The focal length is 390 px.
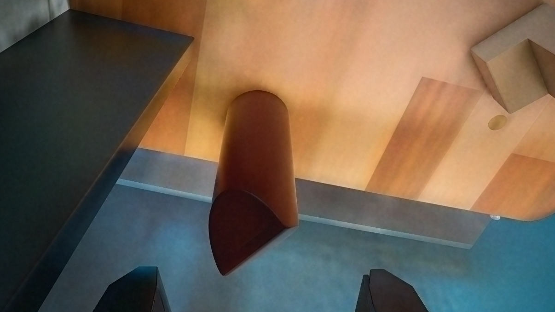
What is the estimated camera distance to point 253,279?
21.5cm

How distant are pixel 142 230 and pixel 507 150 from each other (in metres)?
0.194

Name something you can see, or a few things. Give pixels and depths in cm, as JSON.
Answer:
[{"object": "wooden block", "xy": [522, 79], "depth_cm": 14.4}, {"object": "dark red cylinder", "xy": [263, 165], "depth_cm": 11.8}]

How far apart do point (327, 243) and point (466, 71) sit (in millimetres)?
134

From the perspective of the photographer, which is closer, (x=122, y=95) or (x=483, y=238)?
(x=122, y=95)

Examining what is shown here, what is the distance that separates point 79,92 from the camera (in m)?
0.097

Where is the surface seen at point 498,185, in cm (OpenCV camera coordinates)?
(11.1, 1.5, 19.5)

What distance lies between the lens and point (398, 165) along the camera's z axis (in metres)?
0.186

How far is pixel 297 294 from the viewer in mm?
215

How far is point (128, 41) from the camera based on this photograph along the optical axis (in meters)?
0.129

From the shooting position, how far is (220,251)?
0.368ft

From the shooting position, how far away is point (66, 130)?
0.083 metres

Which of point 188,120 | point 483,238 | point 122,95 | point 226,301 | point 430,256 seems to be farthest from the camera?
point 483,238

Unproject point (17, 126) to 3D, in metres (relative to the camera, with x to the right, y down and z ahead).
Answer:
(-0.054, -0.006, 0.080)

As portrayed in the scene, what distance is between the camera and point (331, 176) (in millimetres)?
189

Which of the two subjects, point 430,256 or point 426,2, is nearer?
point 426,2

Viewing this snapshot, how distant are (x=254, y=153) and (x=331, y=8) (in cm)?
6.4

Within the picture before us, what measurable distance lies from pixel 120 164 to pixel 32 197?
24 mm
